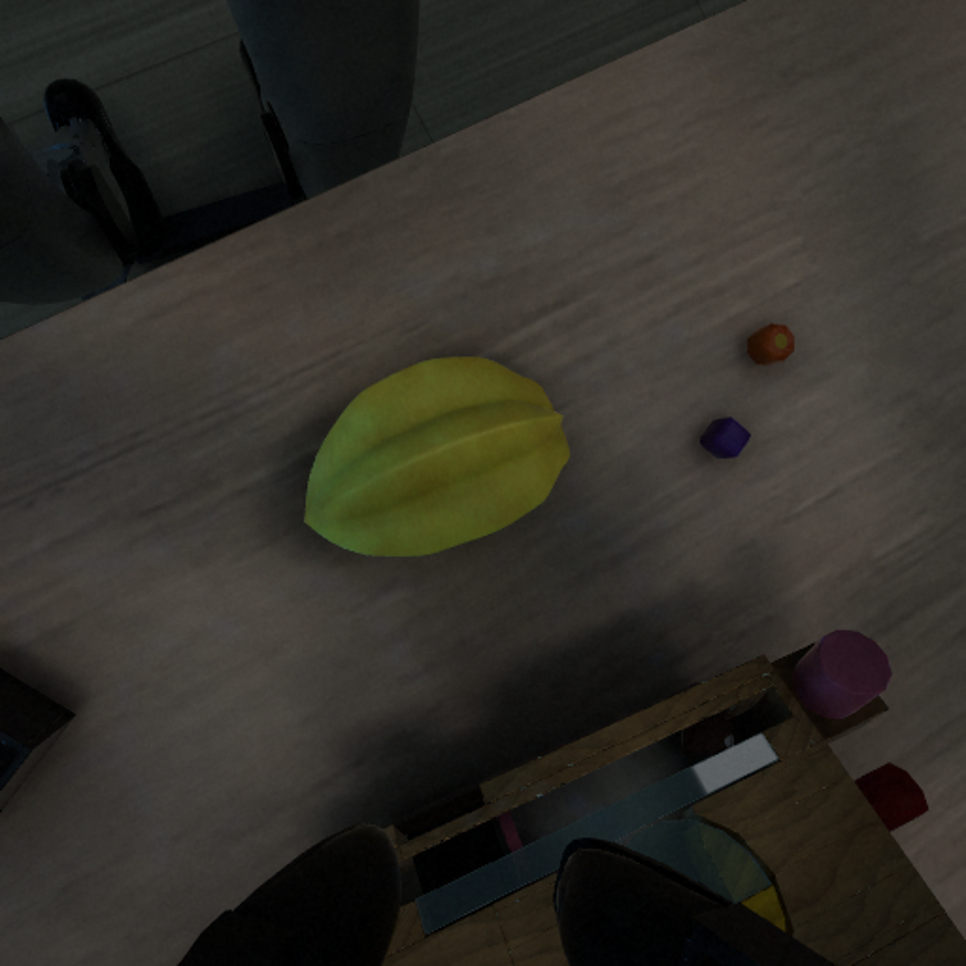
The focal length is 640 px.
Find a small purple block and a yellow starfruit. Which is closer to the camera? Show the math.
Small purple block: pixel (734, 440), depth ≈ 26.9 cm
Yellow starfruit: pixel (455, 478), depth ≈ 21.4 cm
Comparison: 21.4 < 26.9
Closer: yellow starfruit
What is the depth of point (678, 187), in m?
0.282
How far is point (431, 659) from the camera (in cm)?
26.0
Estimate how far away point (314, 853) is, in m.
0.110
